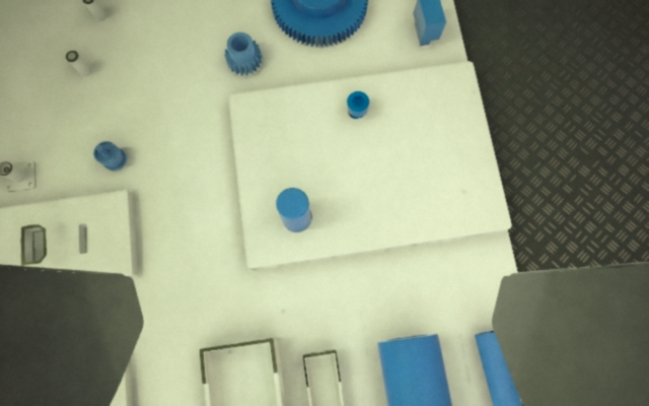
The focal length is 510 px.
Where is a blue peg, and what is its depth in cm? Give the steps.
Position in the image: (296, 199)
Edges: (279, 214), (309, 205)
Apparent span = √((309 - 279)² + (214 - 205)²) = 31 px
Real span ≈ 1.5 cm
Distance from the camera = focal length × real span / apparent span = 510 × 1.5 / 31 = 24.7 cm
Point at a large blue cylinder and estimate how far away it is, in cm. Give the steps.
Position in the image: (407, 362)
Edges: (383, 378), (445, 368)
Apparent span = √((445 - 383)² + (378 - 368)²) = 63 px
Real span ≈ 3.2 cm
Distance from the camera = focal length × real span / apparent span = 510 × 3.2 / 63 = 25.9 cm
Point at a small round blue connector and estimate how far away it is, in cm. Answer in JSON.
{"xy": [113, 162], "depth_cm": 29.5}
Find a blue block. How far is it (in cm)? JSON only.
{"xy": [433, 13], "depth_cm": 30.2}
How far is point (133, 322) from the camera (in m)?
0.09
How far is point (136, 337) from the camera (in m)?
0.09
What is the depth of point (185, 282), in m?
0.29
